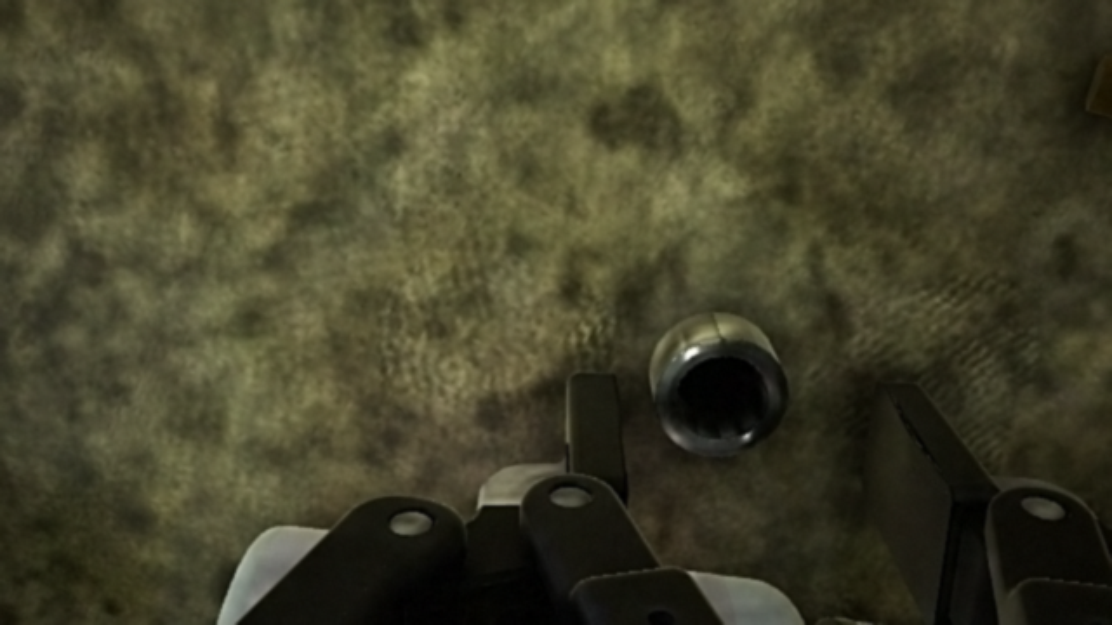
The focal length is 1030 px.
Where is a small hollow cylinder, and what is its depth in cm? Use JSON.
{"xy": [714, 414], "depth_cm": 16.4}
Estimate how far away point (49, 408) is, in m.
0.169
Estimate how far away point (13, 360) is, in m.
0.166
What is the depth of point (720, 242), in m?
0.158
